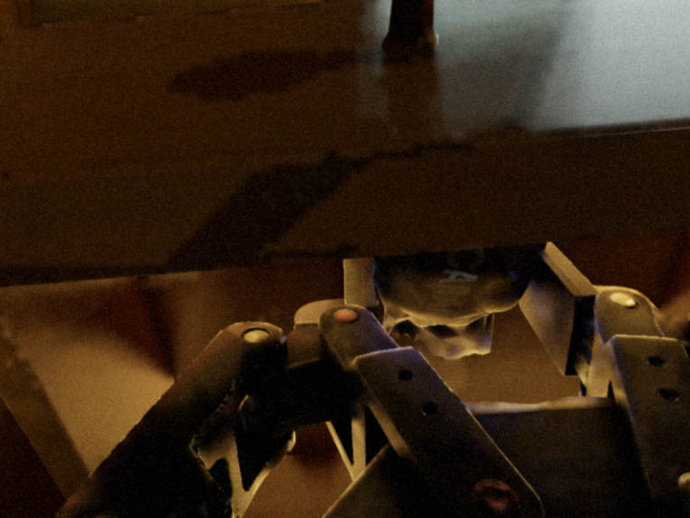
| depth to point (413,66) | 4 inches |
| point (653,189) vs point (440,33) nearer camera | point (653,189) |
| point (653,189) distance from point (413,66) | 2 inches |
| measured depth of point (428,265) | 6 inches |
